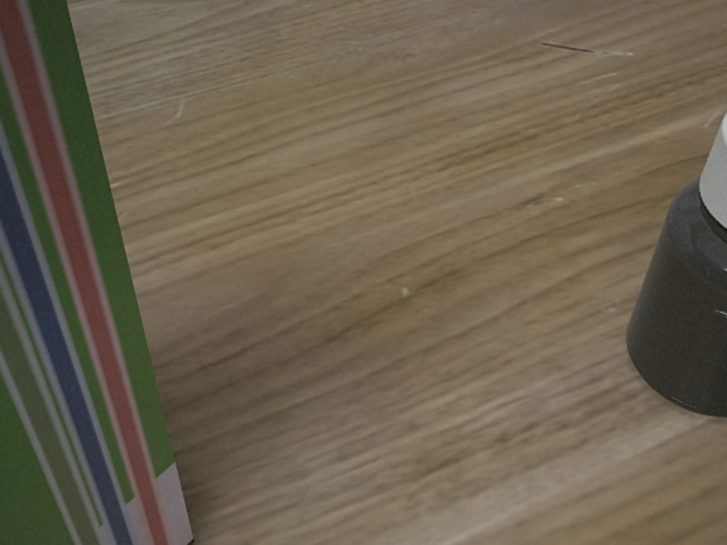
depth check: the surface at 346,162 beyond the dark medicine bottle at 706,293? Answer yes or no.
Yes.
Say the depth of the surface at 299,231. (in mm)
From where the picture was taken, the surface at 299,231 is about 299 mm away.
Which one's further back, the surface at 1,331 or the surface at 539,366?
Between the surface at 1,331 and the surface at 539,366, the object deeper in the scene is the surface at 539,366.
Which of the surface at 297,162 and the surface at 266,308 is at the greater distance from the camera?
Seen from the camera, of the surface at 297,162 and the surface at 266,308 the further one is the surface at 297,162.
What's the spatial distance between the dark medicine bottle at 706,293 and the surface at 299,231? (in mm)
A string stretched from the dark medicine bottle at 706,293 to the surface at 299,231 would measure 132 mm.
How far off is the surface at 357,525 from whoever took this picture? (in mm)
The camera sees the surface at 357,525 at a depth of 227 mm.
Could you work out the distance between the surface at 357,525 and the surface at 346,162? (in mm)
The estimated distance from the surface at 346,162 to the surface at 357,525 is 141 mm.
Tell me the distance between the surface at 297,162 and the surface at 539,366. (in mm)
Measured point to point, the surface at 297,162 and the surface at 539,366 are 117 mm apart.
